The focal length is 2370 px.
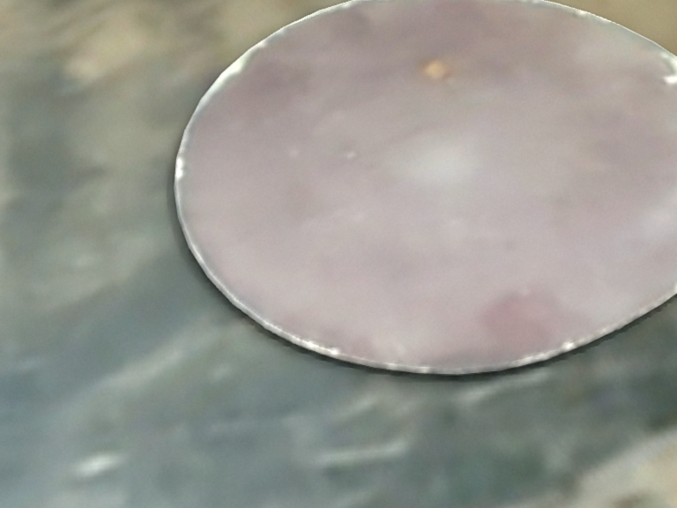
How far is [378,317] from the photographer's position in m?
0.498

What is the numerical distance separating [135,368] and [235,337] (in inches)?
0.87

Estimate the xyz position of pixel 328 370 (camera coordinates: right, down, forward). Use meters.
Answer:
(-0.002, 0.024, 0.491)

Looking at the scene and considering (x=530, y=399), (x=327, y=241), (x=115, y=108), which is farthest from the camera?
(x=115, y=108)

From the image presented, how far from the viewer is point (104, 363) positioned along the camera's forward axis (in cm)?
49.6

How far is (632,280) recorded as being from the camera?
1.645 ft

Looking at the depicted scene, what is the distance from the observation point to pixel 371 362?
0.489m

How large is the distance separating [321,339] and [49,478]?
6.4cm

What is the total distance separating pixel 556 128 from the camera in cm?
53.8

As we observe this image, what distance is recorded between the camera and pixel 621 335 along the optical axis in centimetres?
49.4

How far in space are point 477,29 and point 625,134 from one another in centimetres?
5.1

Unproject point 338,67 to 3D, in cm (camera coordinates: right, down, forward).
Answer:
(0.0, -4.4, 55.7)

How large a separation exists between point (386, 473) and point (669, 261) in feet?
0.268

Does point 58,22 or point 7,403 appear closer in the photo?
point 7,403

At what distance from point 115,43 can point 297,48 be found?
45mm

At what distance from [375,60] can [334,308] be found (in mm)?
82

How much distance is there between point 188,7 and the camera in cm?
58.1

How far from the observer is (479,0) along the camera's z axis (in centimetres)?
57.2

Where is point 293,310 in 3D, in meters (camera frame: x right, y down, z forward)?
(-0.009, 0.012, 0.501)

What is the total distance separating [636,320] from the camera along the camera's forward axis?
49.7 cm

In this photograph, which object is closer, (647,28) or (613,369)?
(613,369)

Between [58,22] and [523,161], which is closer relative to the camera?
[523,161]

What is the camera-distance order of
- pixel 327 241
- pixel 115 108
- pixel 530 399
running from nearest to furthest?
pixel 530 399 → pixel 327 241 → pixel 115 108
